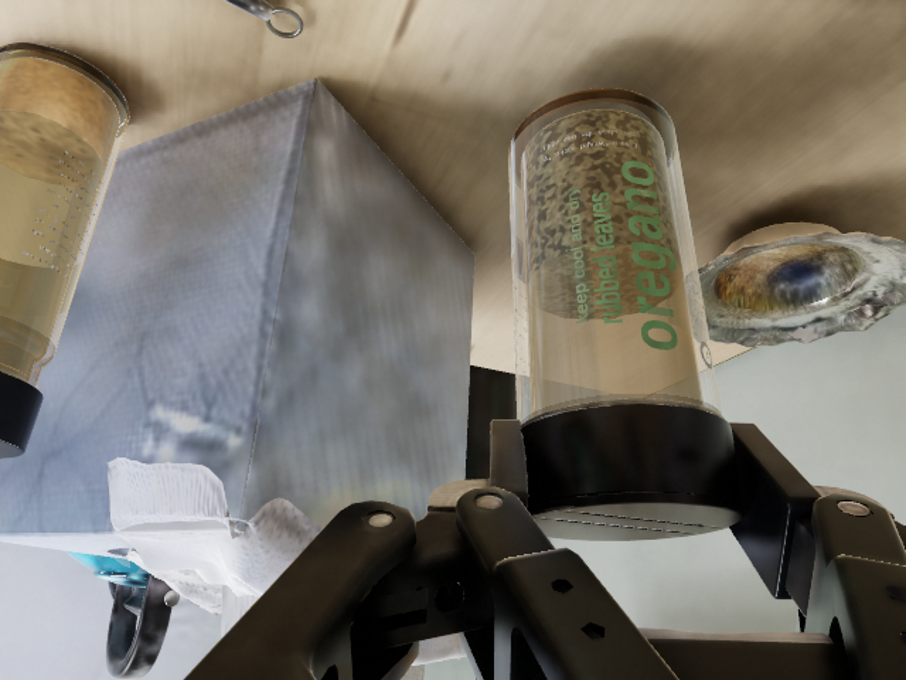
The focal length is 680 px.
Input: How much is the width of the spice jar located at <566, 218>?
Output: around 44 mm
Input: Seen from the camera, which is farther off, the spice jar located at <566, 218> or the small dish?
Output: the small dish
Input: What's the depth of the white tissue located at <152, 495> in this frame?
Output: around 163 mm
Input: Measure the straight-line distance from the small dish located at <748, 282> to the spice jar located at <566, 218>.
Output: around 162 mm
